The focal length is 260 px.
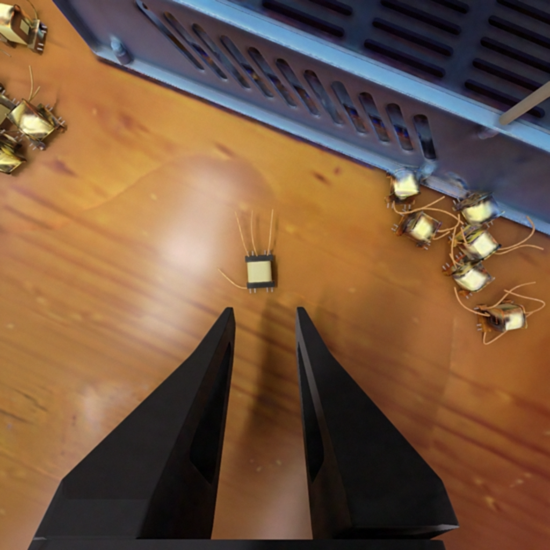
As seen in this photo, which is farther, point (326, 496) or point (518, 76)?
point (518, 76)

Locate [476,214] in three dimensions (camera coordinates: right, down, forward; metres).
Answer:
(0.116, -0.035, 0.148)

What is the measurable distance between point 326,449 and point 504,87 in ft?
0.72

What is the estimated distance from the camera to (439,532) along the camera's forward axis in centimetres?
5.1

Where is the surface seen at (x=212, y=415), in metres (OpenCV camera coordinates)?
(-0.024, 0.054, 0.099)

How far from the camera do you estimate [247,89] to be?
0.465ft

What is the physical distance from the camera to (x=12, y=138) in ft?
0.50

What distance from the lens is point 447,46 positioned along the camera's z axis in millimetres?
155

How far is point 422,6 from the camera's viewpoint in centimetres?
15.3

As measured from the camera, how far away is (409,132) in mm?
128

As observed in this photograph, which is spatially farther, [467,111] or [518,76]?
[518,76]

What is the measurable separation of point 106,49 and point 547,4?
264mm

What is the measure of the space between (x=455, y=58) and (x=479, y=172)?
0.08m

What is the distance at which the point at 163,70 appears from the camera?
0.502ft

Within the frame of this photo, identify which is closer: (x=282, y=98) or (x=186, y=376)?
(x=186, y=376)

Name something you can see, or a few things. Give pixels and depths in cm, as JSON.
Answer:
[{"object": "heaped yellow coil", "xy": [14, 157], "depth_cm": 14.8}, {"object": "yellow transformer coil", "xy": [261, 271], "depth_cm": 14.6}]

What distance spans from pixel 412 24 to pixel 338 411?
0.21 m

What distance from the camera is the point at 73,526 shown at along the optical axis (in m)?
0.04
